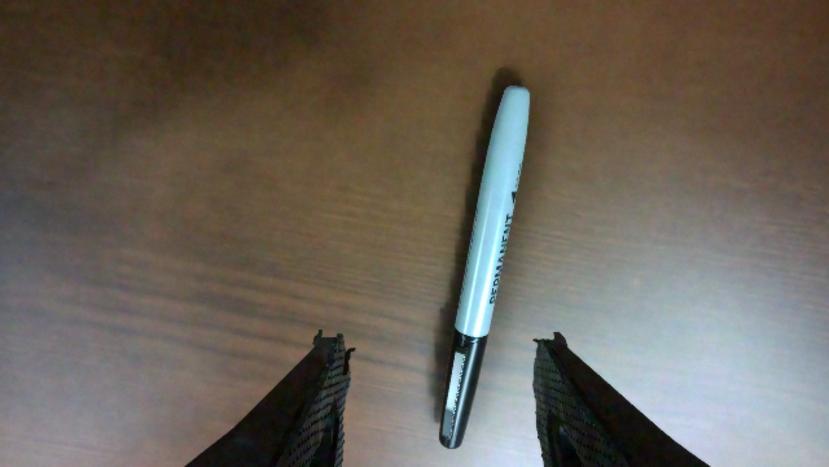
The gripper's remaining advance to be level with the spot at pixel (167, 40) is 9.9cm.
The marker seen at (507, 138) sits 8.3cm from the gripper's fingertips.
Centering the tool tip on the spot at pixel (547, 270) calls for a sideways translation of 4.0cm to the right.
In this camera frame, the fingers aim at the spot at pixel (68, 92) once they move up.
The approach depth from the fingertips to the spot at pixel (547, 270) is about 7.6cm.
The left/right gap between the gripper fingers and the spot at pixel (68, 92) measures 13.4cm to the left.
Centering the tool tip on the spot at pixel (167, 40) calls for a sideways translation of 9.5cm to the left.
